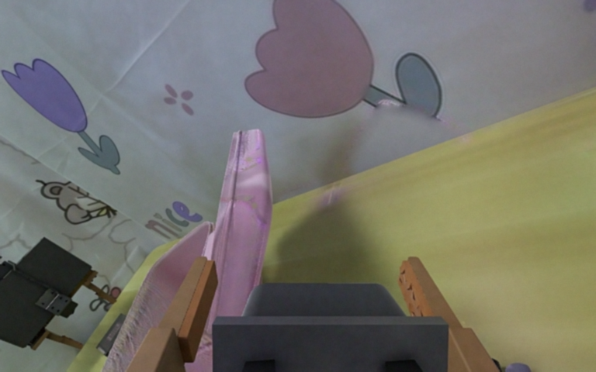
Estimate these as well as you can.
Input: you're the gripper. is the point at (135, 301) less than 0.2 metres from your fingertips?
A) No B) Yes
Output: A)
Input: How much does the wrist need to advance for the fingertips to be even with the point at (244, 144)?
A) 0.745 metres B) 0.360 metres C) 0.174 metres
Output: C)
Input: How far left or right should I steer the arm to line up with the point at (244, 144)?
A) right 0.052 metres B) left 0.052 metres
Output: B)
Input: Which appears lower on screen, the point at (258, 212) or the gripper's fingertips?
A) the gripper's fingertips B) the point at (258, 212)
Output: A)
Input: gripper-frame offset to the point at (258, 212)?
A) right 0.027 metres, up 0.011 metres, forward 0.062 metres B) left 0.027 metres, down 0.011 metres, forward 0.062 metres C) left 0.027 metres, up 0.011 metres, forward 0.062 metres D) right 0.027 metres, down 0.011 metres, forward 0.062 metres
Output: B)
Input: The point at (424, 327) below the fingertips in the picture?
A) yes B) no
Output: A)
